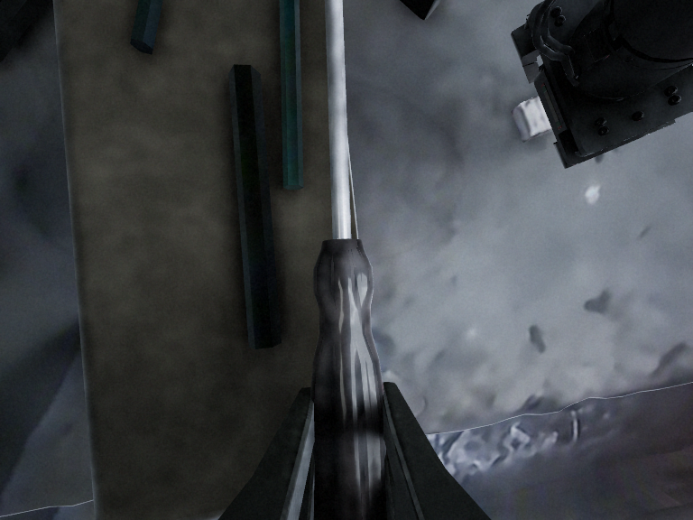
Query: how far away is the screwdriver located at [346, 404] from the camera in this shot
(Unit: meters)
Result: Roughly 0.079 metres
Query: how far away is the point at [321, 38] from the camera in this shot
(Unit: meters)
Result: Roughly 0.127 metres
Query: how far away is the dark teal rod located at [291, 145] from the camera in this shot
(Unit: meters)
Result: Roughly 0.116 metres
